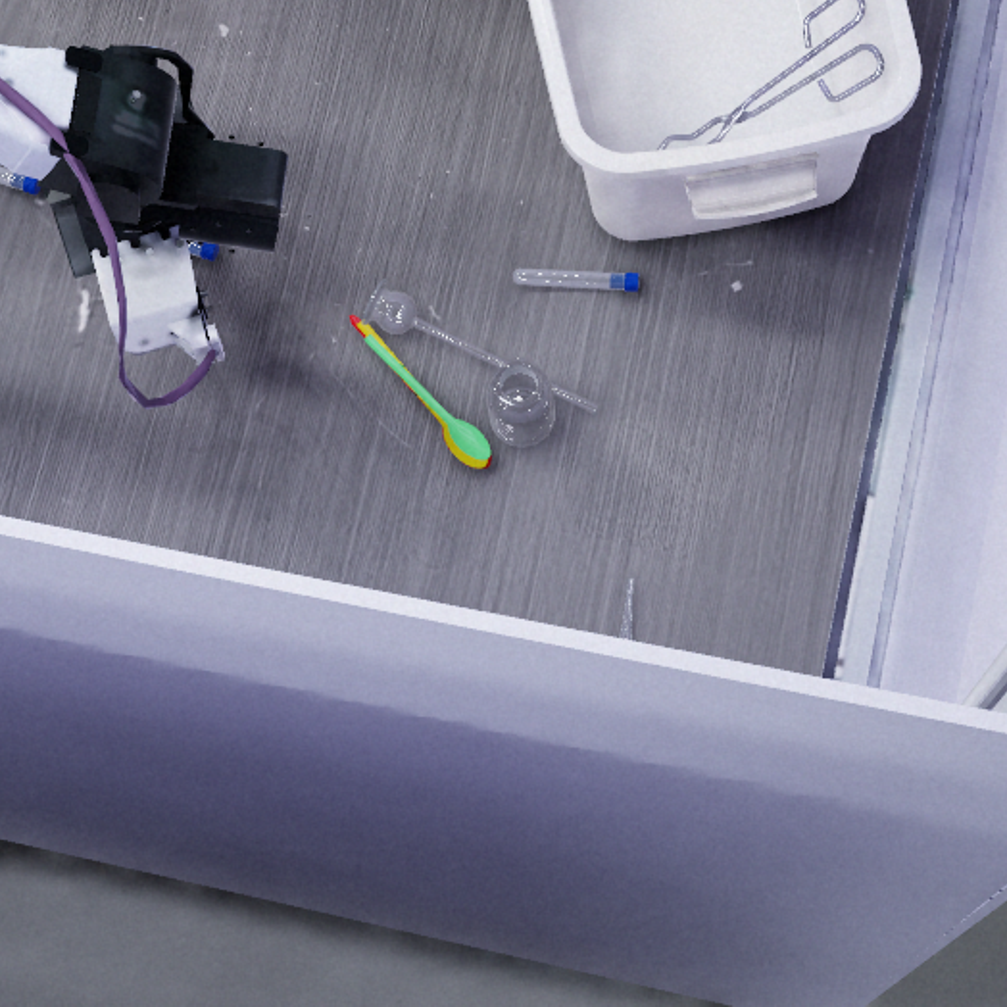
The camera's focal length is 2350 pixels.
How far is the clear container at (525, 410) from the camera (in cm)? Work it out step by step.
Physical size ≈ 4.3 cm
Edges: (488, 406), (553, 398)
Size in the image = √((553 − 488)² + (406 − 398)²) = 65 px
Depth = focal length × physical size / size in the image = 2350 × 4.3 / 65 = 155.5 cm
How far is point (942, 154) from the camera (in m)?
1.667
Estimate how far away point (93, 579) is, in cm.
66.8
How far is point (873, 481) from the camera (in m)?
1.593
